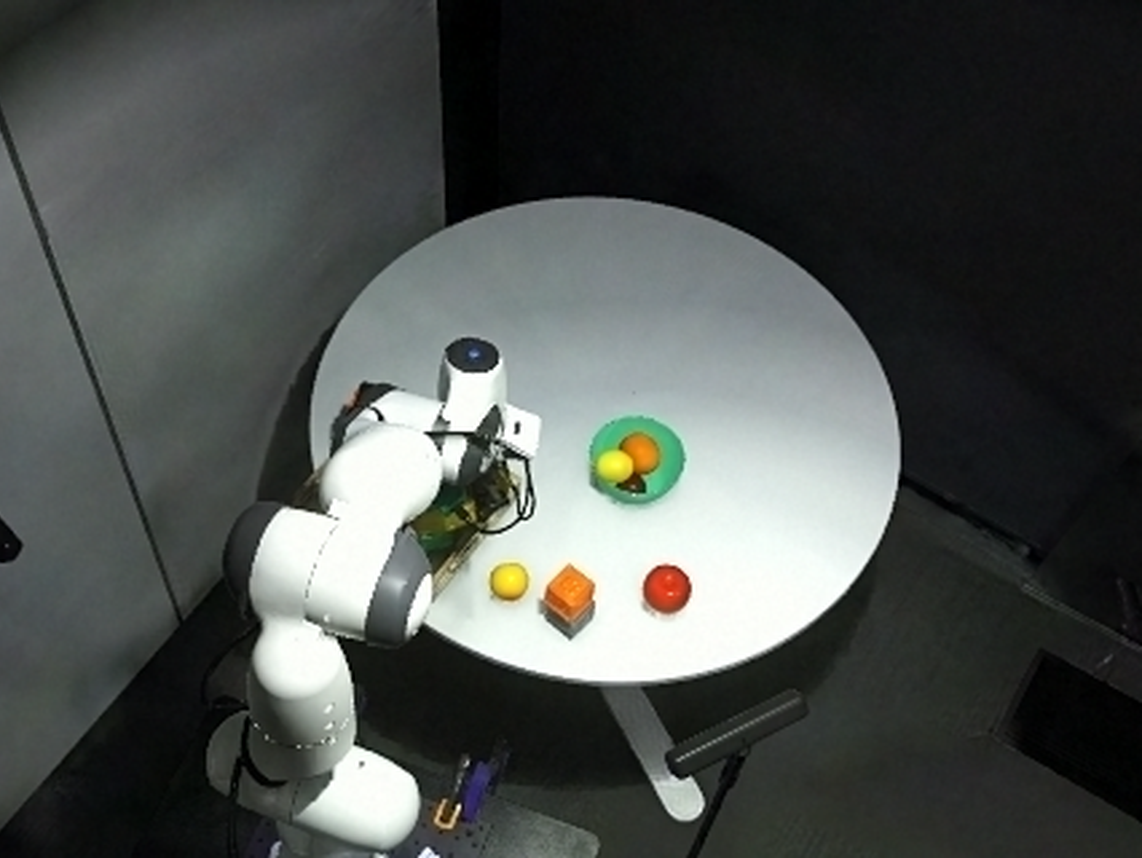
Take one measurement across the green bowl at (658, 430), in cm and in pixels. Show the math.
Physical size ≈ 14.8 cm
Edge pixels: (604, 426), (668, 490)
Size in pixels = √((668 - 604)² + (490 - 426)²) = 91 px
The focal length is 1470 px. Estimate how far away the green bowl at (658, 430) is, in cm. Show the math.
Distance = focal length · physical size / size in pixels = 1470 · 14.8 / 91 = 239.1 cm
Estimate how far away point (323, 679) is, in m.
1.455
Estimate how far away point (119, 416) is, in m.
2.512
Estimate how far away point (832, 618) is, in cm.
310.8
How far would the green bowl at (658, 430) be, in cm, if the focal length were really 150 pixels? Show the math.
Distance = focal length · physical size / size in pixels = 150 · 14.8 / 91 = 24.4 cm
